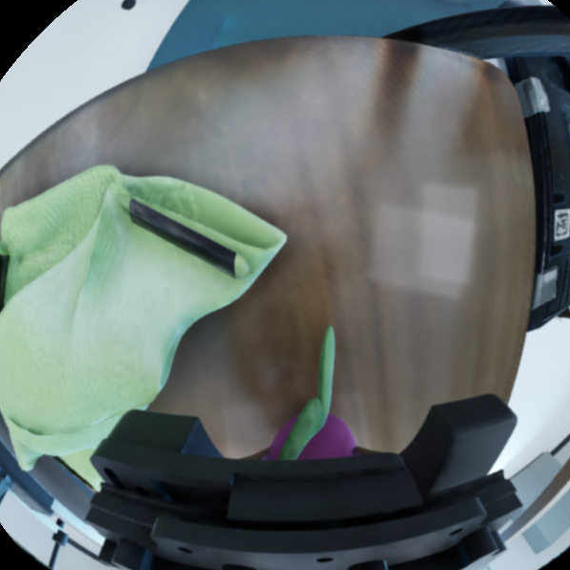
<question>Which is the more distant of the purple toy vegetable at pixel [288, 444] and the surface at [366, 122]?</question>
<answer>surface at [366, 122]</answer>
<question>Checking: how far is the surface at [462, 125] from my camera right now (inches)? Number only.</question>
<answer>4.1</answer>
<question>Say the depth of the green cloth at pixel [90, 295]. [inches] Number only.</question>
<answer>3.0</answer>
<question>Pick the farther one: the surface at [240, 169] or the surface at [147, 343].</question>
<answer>surface at [240, 169]</answer>
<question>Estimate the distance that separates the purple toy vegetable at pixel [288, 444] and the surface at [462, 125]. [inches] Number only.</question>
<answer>6.9</answer>
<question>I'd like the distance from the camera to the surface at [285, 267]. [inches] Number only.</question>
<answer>4.7</answer>
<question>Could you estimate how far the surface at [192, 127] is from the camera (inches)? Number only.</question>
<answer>3.9</answer>
